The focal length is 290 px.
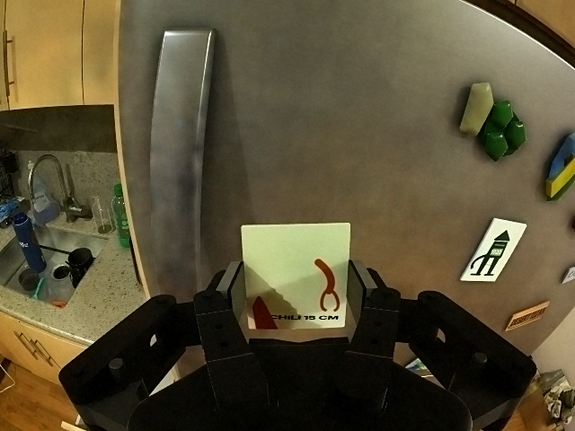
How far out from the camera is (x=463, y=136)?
192mm

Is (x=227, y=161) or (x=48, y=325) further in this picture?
(x=48, y=325)

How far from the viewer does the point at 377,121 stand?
191mm

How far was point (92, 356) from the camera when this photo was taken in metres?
0.07

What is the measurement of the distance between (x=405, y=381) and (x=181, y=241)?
17.4 cm

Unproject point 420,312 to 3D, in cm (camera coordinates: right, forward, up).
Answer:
(5.1, 9.9, -3.7)

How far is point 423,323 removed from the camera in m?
0.10

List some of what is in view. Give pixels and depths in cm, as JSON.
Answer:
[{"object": "green magnet", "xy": [508, 140], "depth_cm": 18.5}, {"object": "rectangular magnet", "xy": [532, 314], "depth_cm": 32.2}, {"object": "cabinet door", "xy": [50, 348], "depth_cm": 77.3}, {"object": "black container", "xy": [79, 268], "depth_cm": 86.0}, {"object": "flat rectangular block", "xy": [306, 259], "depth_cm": 14.8}]

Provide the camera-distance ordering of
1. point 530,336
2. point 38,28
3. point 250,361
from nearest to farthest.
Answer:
point 250,361 < point 530,336 < point 38,28

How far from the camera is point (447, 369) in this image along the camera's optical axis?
0.08 metres

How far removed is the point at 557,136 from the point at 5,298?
1393 mm

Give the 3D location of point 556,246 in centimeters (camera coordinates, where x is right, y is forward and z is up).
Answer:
(34.2, 25.4, -3.9)

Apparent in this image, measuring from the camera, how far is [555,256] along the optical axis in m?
0.26

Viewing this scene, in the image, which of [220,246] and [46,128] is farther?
[46,128]

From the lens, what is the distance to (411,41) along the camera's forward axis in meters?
0.16

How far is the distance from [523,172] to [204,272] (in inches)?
12.67

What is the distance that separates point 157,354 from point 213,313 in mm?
37

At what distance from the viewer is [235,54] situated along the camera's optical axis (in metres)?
0.17
